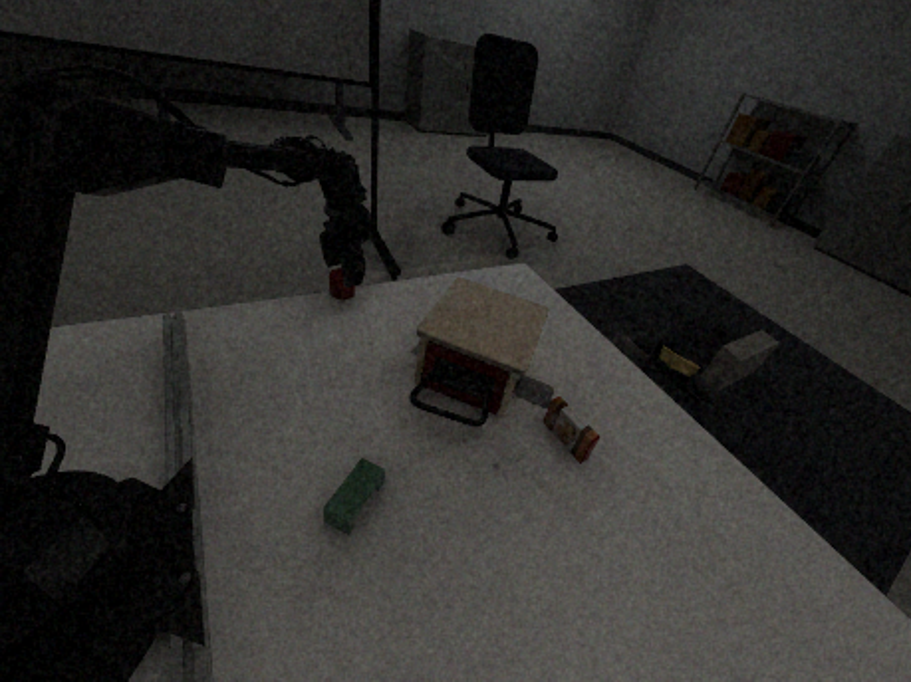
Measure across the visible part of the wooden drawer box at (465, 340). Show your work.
Physical span: about 15.2 cm
Opposite edges: (419, 323), (529, 363)
Span in the image = sqrt((529 - 419)^2 + (363 - 323)^2) = 117 px
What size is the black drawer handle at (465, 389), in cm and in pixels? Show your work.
Physical span: about 11.4 cm
Opposite edges: (422, 374), (499, 402)
Span in the image = sqrt((499 - 422)^2 + (402 - 374)^2) = 82 px
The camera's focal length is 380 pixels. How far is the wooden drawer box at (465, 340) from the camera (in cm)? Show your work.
Depth = focal length * physical span / span in the image = 380 * 15.2 / 117 = 49.4 cm
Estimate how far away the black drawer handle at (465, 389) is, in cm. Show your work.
Depth = focal length * physical span / span in the image = 380 * 11.4 / 82 = 52.8 cm
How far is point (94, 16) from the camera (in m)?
1.211
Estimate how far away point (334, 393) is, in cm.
50.9
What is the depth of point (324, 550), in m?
0.368
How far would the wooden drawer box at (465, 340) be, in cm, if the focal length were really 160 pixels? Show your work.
Depth = focal length * physical span / span in the image = 160 * 15.2 / 117 = 20.8 cm
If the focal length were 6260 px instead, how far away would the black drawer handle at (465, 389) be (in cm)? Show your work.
Depth = focal length * physical span / span in the image = 6260 * 11.4 / 82 = 870.3 cm
